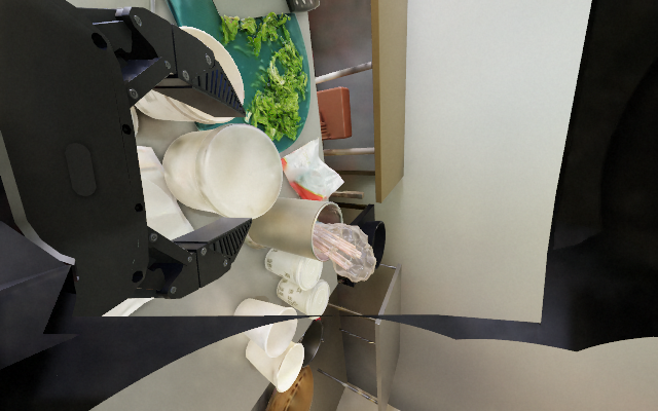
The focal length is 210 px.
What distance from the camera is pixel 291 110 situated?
41.5 cm

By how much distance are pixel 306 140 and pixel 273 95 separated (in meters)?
0.15

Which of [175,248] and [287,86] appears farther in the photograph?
[287,86]

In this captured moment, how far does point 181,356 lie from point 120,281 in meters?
0.07

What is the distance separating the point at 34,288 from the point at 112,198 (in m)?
0.06

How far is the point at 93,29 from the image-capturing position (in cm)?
5.5

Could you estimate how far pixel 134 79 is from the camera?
81 millimetres

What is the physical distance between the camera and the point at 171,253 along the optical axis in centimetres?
10.0

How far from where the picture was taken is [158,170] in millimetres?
261

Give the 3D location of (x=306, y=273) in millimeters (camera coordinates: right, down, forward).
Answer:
(-42, 131, 406)

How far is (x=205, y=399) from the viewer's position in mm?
357

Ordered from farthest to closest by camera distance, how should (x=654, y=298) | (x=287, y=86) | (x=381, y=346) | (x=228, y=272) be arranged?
1. (x=381, y=346)
2. (x=287, y=86)
3. (x=228, y=272)
4. (x=654, y=298)

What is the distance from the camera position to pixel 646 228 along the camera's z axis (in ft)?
0.04

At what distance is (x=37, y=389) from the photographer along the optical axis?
0.01m

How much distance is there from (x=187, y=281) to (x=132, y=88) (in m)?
0.09

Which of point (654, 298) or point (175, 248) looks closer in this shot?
point (654, 298)

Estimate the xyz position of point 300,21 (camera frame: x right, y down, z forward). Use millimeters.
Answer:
(-64, -418, 478)

